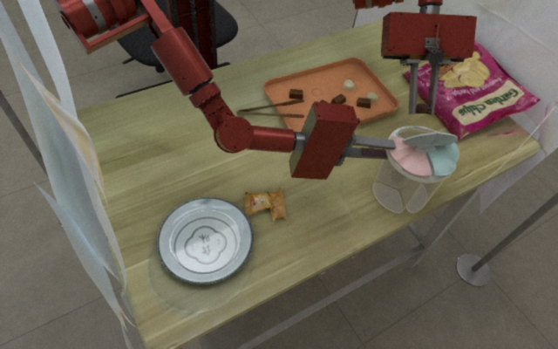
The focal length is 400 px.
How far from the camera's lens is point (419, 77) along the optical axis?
3.578 ft

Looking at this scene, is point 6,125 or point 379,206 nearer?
point 379,206

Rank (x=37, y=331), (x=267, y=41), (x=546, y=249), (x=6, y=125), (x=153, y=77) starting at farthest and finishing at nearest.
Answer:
(x=267, y=41), (x=153, y=77), (x=6, y=125), (x=546, y=249), (x=37, y=331)

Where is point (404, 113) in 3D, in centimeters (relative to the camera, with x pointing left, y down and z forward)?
(-32.3, -15.7, 104.1)

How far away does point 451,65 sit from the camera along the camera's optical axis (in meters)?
1.083

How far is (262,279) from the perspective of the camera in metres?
0.751

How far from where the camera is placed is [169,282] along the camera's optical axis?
0.735 m

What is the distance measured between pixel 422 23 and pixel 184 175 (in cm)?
56.2

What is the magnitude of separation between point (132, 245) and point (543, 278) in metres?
1.603

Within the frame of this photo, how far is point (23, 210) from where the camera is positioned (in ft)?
5.295

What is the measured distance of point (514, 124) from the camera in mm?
1049

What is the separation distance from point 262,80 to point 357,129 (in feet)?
0.935

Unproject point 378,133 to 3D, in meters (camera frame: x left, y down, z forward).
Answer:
(-0.246, -0.100, 0.992)

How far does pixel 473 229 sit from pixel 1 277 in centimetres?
185.6

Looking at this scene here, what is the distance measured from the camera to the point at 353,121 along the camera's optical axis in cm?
67.6

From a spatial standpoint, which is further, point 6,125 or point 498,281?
point 6,125

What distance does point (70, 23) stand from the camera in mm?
563

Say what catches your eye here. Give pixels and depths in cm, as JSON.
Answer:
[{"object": "orange snack packet", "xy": [253, 204], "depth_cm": 82.5}, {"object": "white plate", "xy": [202, 244], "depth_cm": 77.8}, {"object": "clear compartment jar", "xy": [411, 173], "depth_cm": 74.0}]
